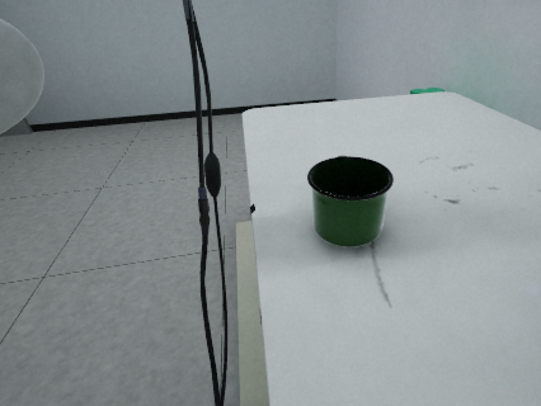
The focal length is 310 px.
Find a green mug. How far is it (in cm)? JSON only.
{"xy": [354, 204], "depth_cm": 32.9}
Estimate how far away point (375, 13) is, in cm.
170.6
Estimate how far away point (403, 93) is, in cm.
152.6
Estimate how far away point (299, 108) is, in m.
0.81
